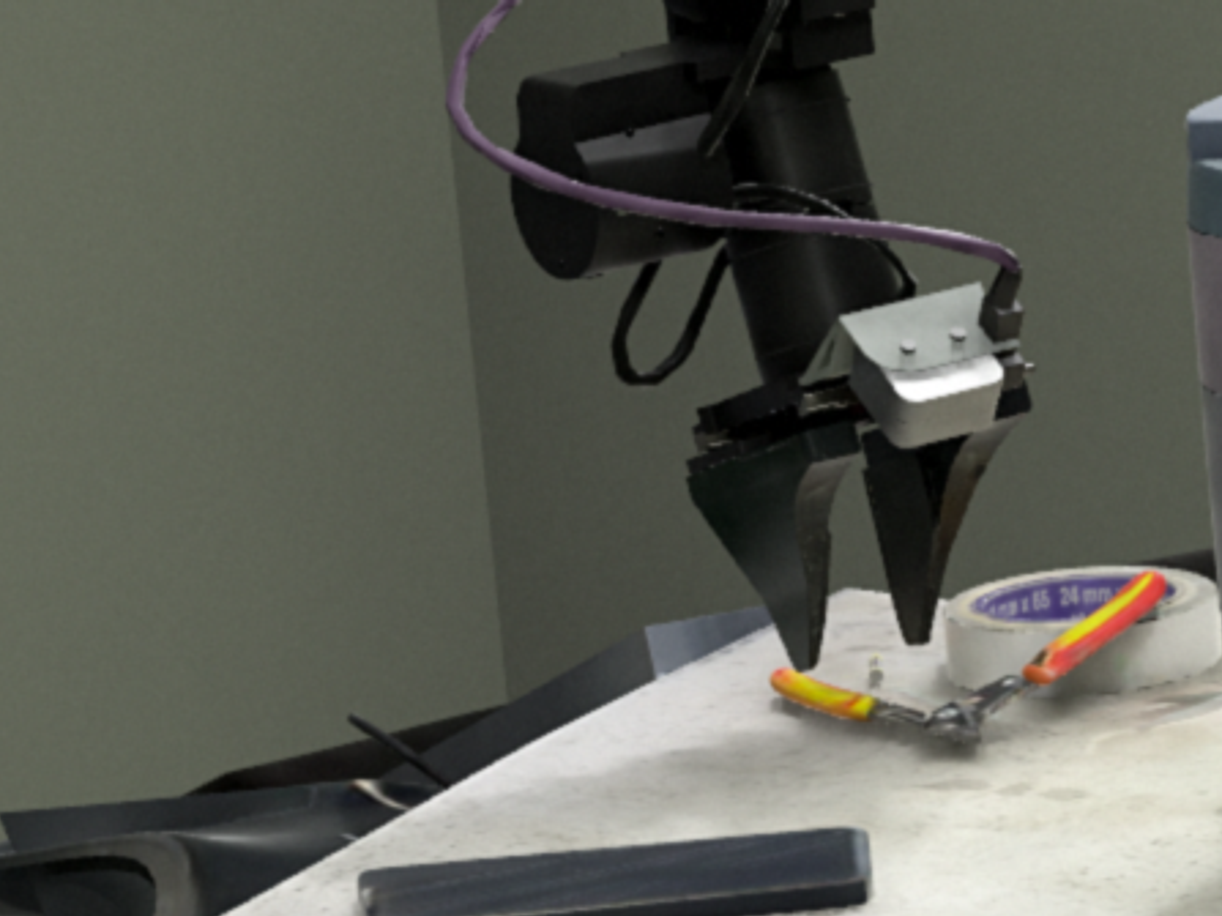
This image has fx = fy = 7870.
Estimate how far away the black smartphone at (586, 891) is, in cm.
262.3
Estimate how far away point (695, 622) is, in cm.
386.8
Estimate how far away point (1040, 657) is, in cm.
283.7
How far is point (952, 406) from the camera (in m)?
2.73
